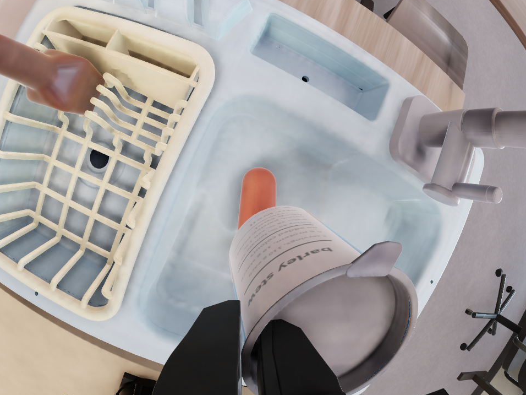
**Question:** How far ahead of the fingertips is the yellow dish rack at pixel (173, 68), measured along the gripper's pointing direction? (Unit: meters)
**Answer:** 0.106 m

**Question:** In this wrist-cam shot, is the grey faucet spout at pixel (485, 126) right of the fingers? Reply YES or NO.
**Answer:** YES

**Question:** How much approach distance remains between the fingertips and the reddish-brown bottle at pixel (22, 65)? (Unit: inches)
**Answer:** 0.5 in

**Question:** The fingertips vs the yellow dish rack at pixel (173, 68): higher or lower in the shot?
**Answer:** lower

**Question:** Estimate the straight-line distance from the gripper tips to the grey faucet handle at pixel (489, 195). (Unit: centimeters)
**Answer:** 12.4 cm

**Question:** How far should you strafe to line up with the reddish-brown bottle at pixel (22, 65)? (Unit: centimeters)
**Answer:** left: 9.8 cm

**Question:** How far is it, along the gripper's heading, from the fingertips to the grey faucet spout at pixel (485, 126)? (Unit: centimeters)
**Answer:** 3.0 cm

